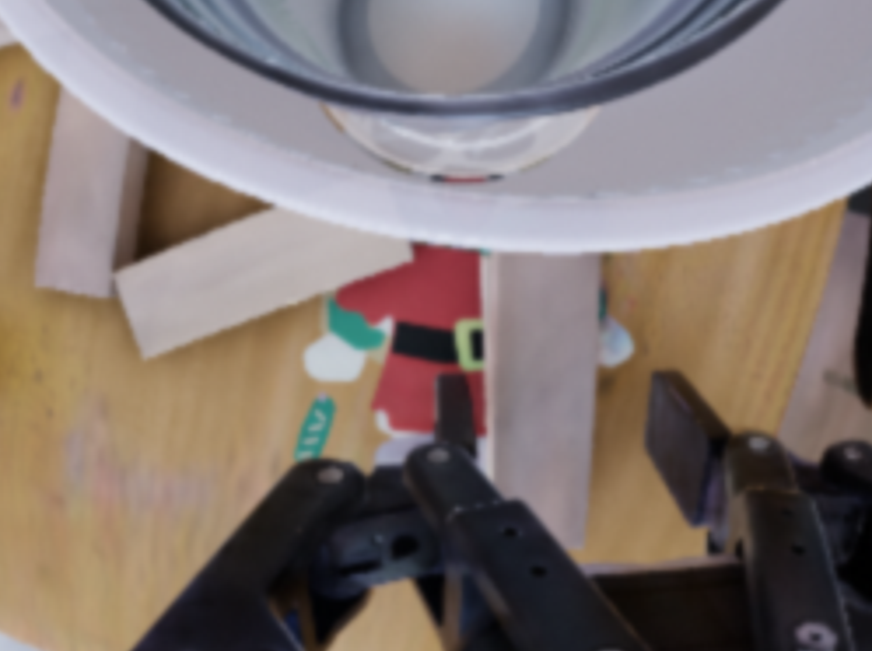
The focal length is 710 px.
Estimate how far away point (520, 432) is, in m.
0.165
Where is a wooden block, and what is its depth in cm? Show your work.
Pixel: (271, 264)
Endpoints: (245, 217), (279, 307)
Size in the image = sqrt((279 - 245)**2 + (307 - 217)**2) = 96 px
Physical size ~ 2.4 cm
Distance = focal length * physical size / size in the image = 710 * 2.4 / 96 = 17.8 cm
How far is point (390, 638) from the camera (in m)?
0.205
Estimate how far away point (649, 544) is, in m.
0.201
